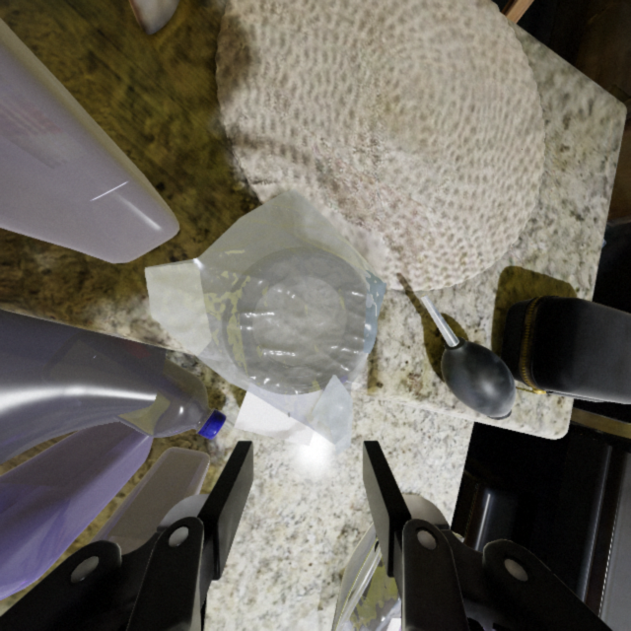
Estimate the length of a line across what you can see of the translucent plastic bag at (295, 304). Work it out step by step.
Physical span ≈ 15.8 cm
Edges: (225, 380), (351, 244)
Apparent span = √((351 - 225)² + (380 - 244)²) = 185 px
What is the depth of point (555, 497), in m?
0.954
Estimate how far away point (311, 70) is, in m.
0.191
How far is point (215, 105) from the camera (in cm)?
17.8
